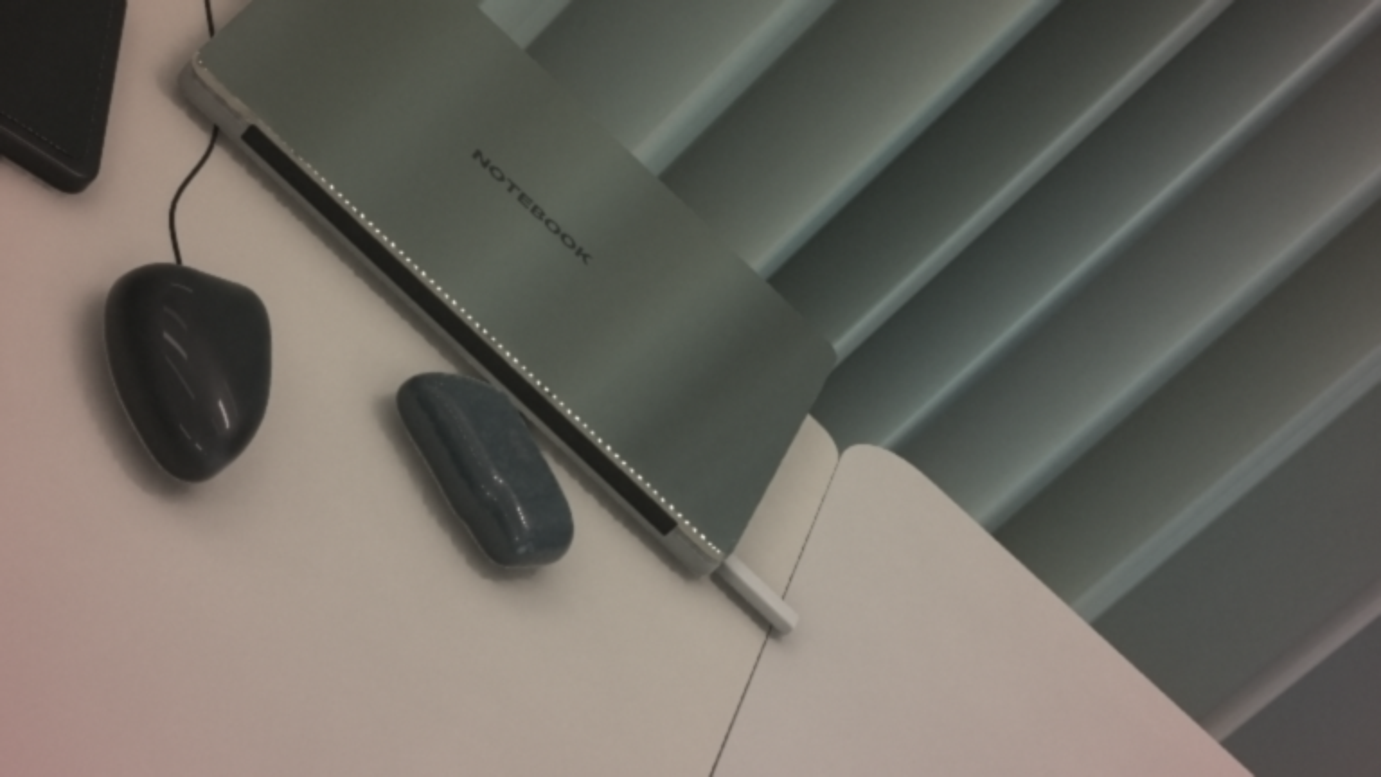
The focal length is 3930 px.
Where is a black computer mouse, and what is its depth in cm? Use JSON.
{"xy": [175, 394], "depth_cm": 134.1}
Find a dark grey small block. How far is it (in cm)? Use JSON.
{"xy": [511, 472], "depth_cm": 145.7}
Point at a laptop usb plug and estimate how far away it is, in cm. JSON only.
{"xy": [766, 605], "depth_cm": 155.6}
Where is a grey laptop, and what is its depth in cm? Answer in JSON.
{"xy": [561, 223], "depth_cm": 161.9}
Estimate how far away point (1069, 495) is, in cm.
338.4
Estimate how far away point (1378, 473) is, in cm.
329.5
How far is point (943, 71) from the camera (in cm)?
322.5
